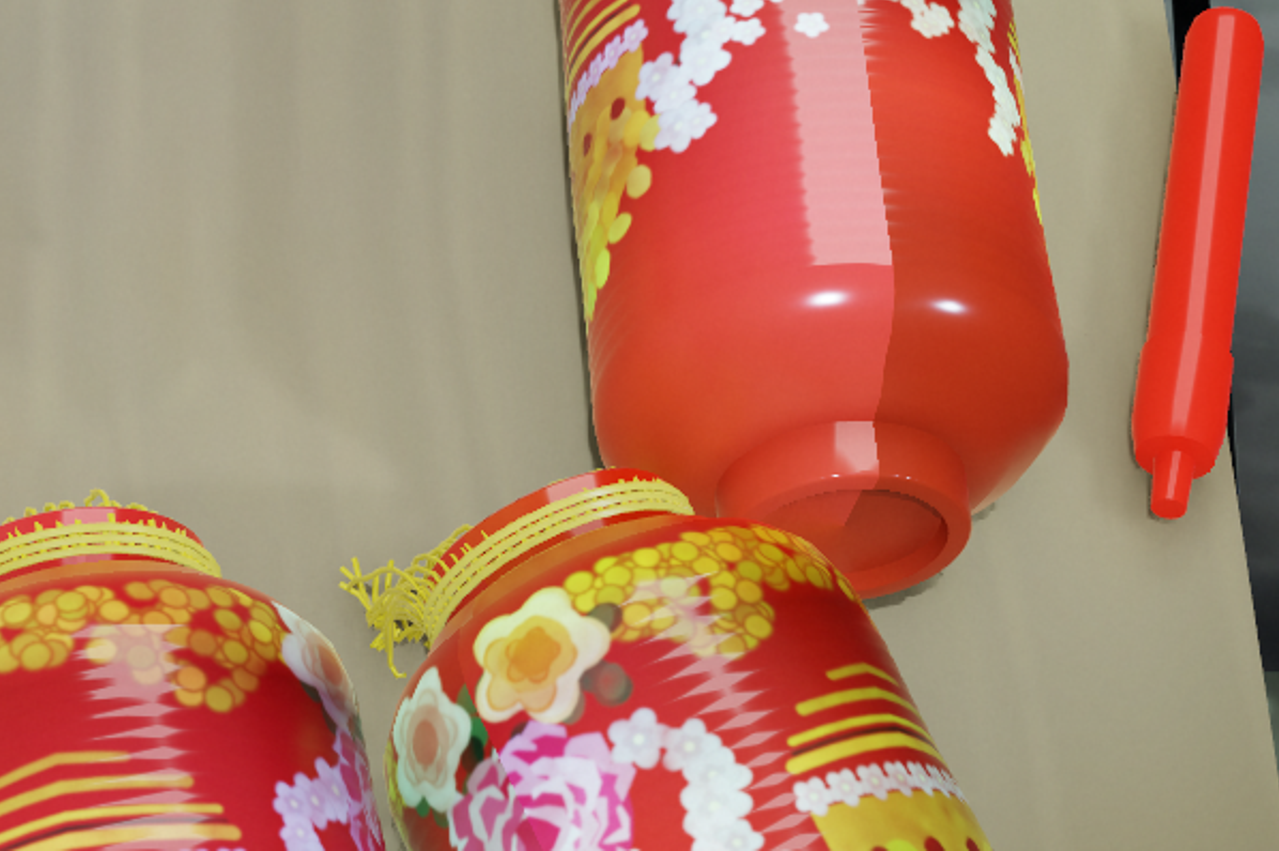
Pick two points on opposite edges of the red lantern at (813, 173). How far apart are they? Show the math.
Physical size ≈ 10.5 cm
Endpoints: (573, 197), (1032, 153)
Size in pixels = √((1032 − 573)² + (197 − 153)²) = 461 px
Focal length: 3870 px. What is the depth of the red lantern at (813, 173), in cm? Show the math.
Distance from the camera = focal length × physical size ÷ size in pixels = 3870 × 10.5 ÷ 461 = 88.1 cm
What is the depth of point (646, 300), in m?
0.848
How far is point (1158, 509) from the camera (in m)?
0.927
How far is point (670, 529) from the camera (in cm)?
78.9
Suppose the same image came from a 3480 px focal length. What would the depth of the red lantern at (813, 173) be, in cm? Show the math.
Distance from the camera = focal length × physical size ÷ size in pixels = 3480 × 10.5 ÷ 461 = 79.3 cm
